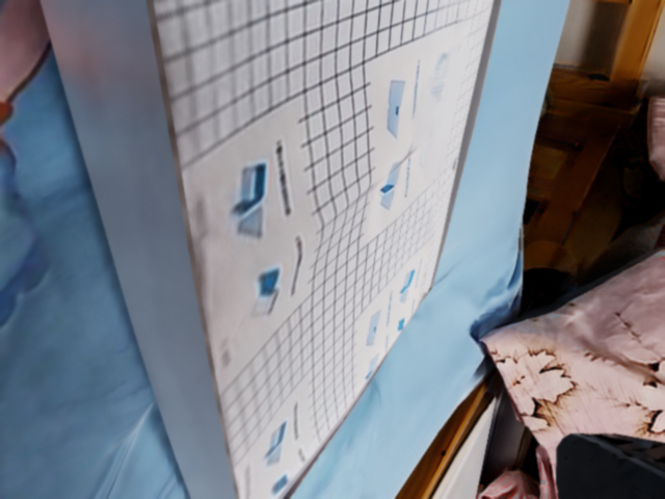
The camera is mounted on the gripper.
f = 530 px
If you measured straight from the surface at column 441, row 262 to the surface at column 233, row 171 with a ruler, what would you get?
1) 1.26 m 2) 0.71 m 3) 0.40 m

3) 0.40 m

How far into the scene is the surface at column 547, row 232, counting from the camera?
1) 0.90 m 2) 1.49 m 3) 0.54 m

1) 0.90 m

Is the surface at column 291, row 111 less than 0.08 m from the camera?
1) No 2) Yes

1) No

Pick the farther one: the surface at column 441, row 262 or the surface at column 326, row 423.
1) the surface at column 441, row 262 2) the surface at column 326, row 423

1) the surface at column 441, row 262

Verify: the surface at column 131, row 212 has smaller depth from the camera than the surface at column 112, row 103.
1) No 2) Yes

1) No

